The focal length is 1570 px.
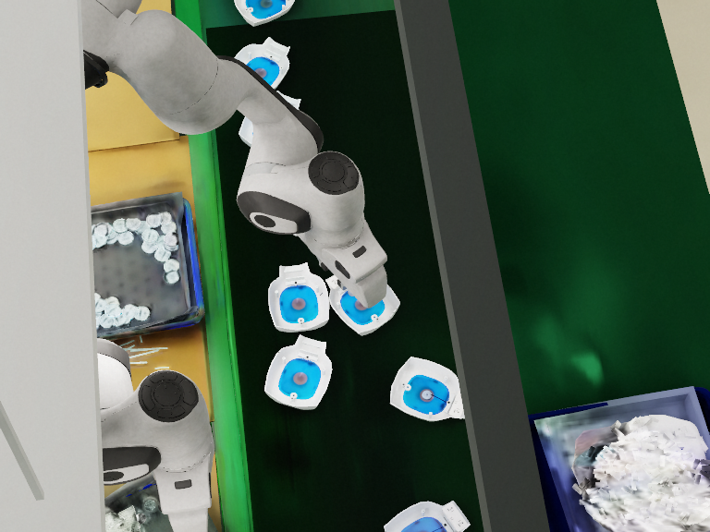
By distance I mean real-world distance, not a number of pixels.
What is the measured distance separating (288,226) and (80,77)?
0.844 meters

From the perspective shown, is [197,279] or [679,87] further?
[679,87]

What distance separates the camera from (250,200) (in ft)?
7.223

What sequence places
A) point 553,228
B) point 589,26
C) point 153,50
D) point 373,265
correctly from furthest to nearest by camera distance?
point 589,26 > point 553,228 > point 373,265 > point 153,50

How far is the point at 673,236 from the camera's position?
2.479m

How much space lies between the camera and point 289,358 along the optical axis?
7.795ft

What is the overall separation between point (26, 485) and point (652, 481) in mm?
1246

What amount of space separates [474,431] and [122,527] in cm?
146.0

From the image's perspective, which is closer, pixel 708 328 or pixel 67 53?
pixel 67 53

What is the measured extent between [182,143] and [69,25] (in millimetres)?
1141

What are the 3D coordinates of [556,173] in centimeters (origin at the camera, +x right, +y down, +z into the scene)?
(32.6, -15.0, 253.7)

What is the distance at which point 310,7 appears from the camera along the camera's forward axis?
2.709 m

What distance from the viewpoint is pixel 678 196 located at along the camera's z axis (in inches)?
99.04

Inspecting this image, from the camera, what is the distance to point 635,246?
8.106 feet

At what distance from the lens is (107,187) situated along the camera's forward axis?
2.518 meters

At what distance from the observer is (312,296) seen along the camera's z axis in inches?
95.58

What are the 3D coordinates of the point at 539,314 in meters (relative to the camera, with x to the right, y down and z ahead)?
(0.283, 0.074, 2.412)
